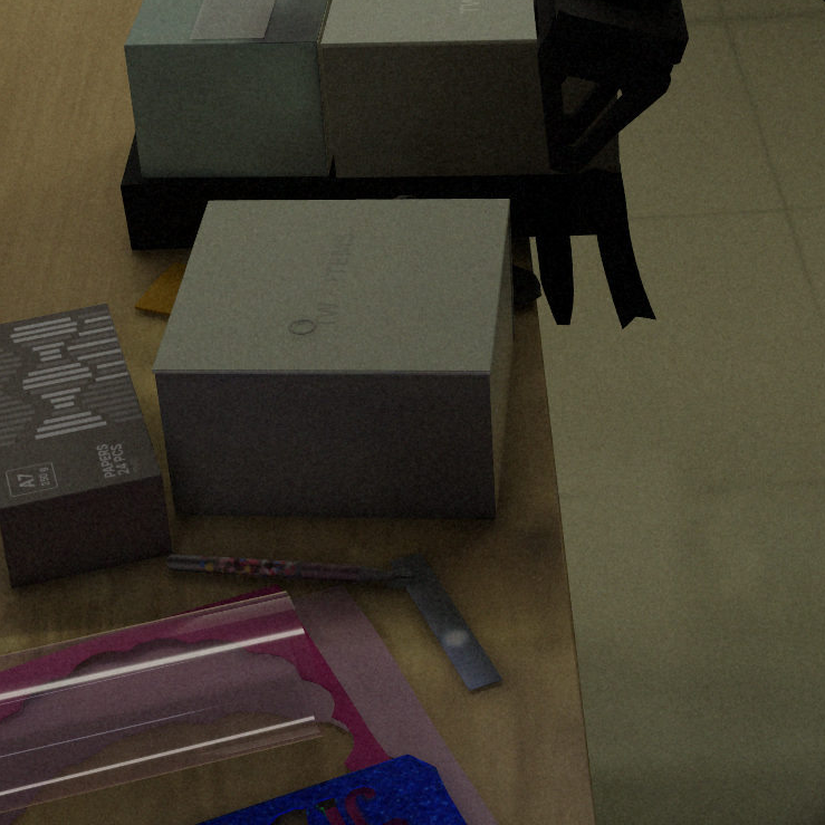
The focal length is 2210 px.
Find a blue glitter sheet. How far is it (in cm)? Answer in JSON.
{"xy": [431, 803], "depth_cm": 107.9}
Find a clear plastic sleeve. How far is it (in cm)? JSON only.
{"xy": [59, 699], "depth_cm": 107.9}
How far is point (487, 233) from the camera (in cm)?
133.7
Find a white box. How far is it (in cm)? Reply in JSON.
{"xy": [404, 408], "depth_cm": 123.4}
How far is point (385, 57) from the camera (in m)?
1.449
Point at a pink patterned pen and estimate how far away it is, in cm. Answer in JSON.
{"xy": [276, 572], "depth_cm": 123.2}
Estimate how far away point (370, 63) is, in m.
1.452
